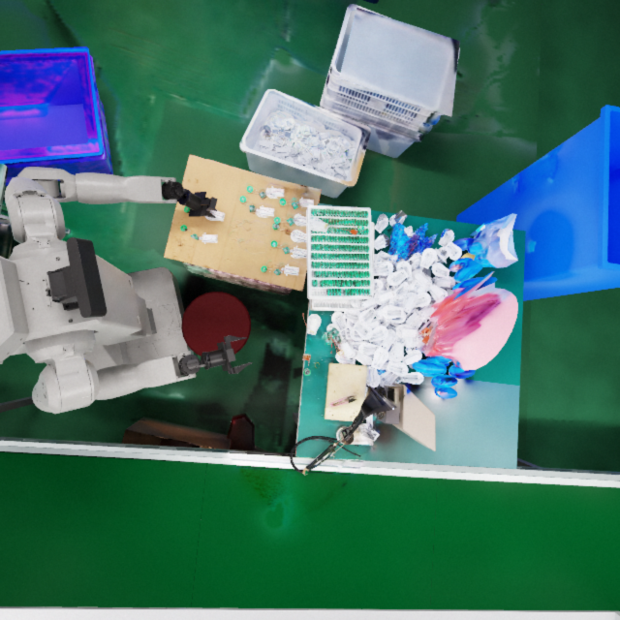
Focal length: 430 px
Q: Give me the depth of the pink-red plastic bag at <456, 332>.
(1) 1.58 meters
(2) 0.37 meters
(3) 0.76 meters
A: (1)
Q: Where along the depth axis is the beige angular block at <417, 429>, counting from the camera?
(1) 6.24 meters
(2) 2.49 meters
(3) 3.94 meters
(4) 1.58 meters
A: (4)
Q: From where the camera stands, is the white tray at <322, 293> or the spot at <69, 21> closer?
(1) the spot at <69, 21>
(2) the white tray at <322, 293>
A: (2)
Q: The white plastic crate at <401, 73> or the spot at <152, 514>: which one is nearer the camera?
(1) the white plastic crate at <401, 73>
(2) the spot at <152, 514>
A: (2)
Q: What's the camera's distance to the brown board at <246, 251>?
(1) 1.19 meters
(2) 0.77 meters
(3) 1.82 meters
(4) 0.50 meters
A: (3)
Q: I want to know how far the spot at <166, 407> is from the camera.
(1) 3.24 meters
(2) 4.59 meters
(3) 2.29 meters
A: (3)
Q: Tell me: the spot at <498, 417> or the spot at <37, 109>, which is nearer the camera?
(1) the spot at <37, 109>
(2) the spot at <498, 417>
A: (2)
Q: Of the spot at <278, 26> and the spot at <97, 408>, which lies nearer to the camera?
(1) the spot at <278, 26>
(2) the spot at <97, 408>
A: (2)
